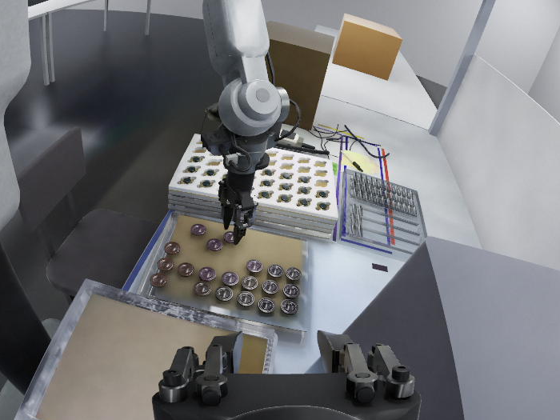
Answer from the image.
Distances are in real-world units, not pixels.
| d(point column 455, row 406, point column 446, row 286) | 10.3 centimeters. |
| greater camera distance (point column 455, row 406, point column 224, row 386) | Point column 455, row 406. |
| sensor-to-point column 446, row 286 distance | 26.9 centimeters. |
